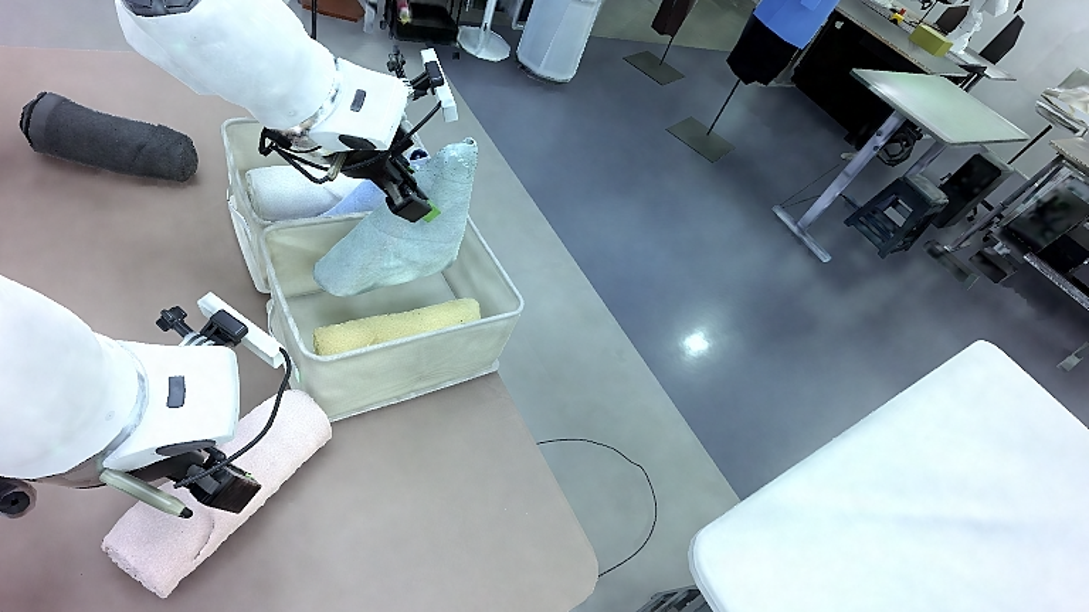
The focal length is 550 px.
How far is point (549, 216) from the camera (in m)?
2.59
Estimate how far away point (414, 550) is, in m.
0.64
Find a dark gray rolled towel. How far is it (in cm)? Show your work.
Location: (131, 143)
Edges: (100, 169), (116, 115)
Size in pixels = √((116 − 100)² + (169 − 115)²) = 56 px
Actual size ≈ 8.6 cm
Depth = focal length × actual size ÷ size in pixels = 550 × 8.6 ÷ 56 = 84.5 cm
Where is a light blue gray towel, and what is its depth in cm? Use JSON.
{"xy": [362, 265], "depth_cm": 69.0}
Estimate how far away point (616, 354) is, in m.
2.15
